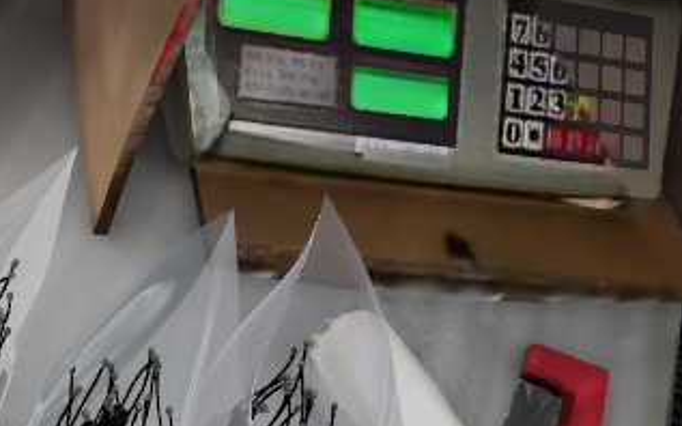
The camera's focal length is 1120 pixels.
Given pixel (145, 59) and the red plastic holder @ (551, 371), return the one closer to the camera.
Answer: I'd say pixel (145, 59).
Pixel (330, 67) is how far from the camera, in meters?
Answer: 0.631 meters, roughly.
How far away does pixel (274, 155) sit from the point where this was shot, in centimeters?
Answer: The depth is 61.1 centimeters.
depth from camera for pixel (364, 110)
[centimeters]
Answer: That's 64.0 centimeters.
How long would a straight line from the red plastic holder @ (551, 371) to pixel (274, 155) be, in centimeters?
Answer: Around 19.4 centimeters.
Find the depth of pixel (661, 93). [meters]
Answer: The depth is 0.746 meters.
